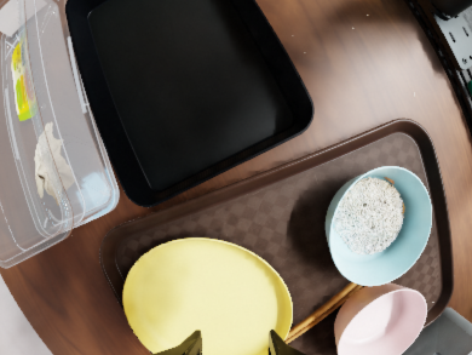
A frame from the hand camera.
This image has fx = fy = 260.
**Which way should I jog the tool to line it up with the light blue bowl at 418,222, left or right? Answer in a sentence.**
To reach the light blue bowl at 418,222, the hand has to go right.

**Relative to the gripper's current aim, how far over and up or down is the spot at 270,235? Answer in a sentence.**
The lateral and vertical move bringing the gripper in line with the spot at 270,235 is 1.2 inches to the right and 1.4 inches up.

**How much does the wrist need to advance for the fingertips to be even with the light blue bowl at 418,222? Answer in a sentence.**
The axial distance from the jaws to the light blue bowl at 418,222 is 3.8 inches.

